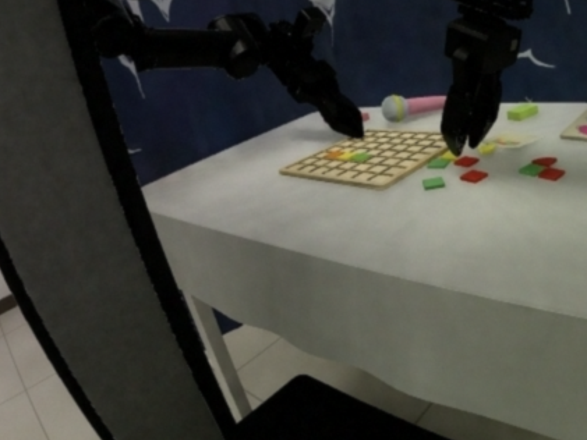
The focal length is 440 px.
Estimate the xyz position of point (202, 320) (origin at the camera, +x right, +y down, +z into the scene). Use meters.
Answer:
(-0.184, 0.209, 0.880)

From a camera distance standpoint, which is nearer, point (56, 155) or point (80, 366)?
point (56, 155)

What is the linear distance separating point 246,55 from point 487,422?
39.77 inches

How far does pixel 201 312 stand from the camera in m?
0.875

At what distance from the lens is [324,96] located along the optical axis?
77.5 cm

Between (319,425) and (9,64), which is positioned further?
(319,425)

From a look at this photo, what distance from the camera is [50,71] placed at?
192 millimetres

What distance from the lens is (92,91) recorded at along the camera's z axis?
8.36 inches

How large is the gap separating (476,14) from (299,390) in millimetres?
743

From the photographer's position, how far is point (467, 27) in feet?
1.371

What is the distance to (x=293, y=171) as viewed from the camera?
0.664 m

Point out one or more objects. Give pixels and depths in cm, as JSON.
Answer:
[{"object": "wooden grid board", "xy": [400, 149], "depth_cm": 64.1}, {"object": "pattern card", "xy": [522, 139], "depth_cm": 57.3}, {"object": "pink toy microphone", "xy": [393, 113], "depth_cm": 79.8}]

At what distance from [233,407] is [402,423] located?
44.3cm

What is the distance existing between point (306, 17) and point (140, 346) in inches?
24.78

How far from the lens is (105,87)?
0.713 ft

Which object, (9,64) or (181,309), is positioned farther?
(181,309)

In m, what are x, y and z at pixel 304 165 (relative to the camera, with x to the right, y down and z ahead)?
(0.018, -0.086, 0.693)

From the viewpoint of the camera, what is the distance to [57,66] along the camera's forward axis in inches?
7.63
